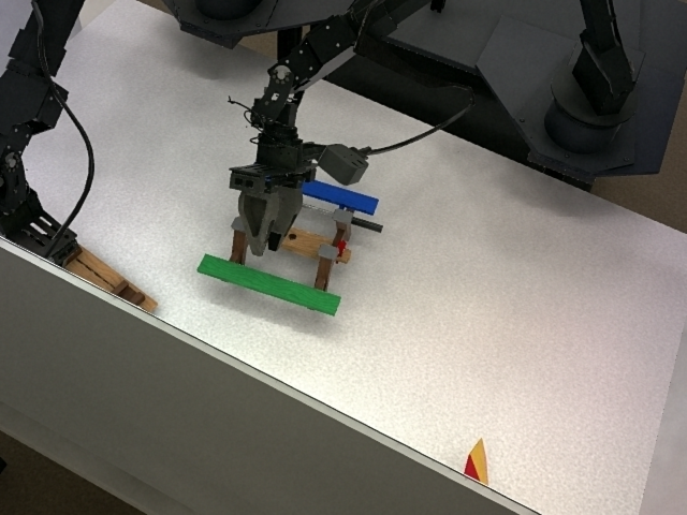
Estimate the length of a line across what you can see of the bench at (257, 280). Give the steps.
Real size: about 19.0 cm
Edge pixels: (200, 262), (337, 306)
Size in the image = sqrt((337 - 200)^2 + (306 - 262)^2) = 144 px
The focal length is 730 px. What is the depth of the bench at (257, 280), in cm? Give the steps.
Depth = focal length * real size / size in the image = 730 * 19.0 / 144 = 96.3 cm
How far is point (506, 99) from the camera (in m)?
1.117
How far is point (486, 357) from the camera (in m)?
0.980
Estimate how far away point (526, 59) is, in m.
1.173
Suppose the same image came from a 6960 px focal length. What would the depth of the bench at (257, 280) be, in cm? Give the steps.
Depth = focal length * real size / size in the image = 6960 * 19.0 / 144 = 918.3 cm
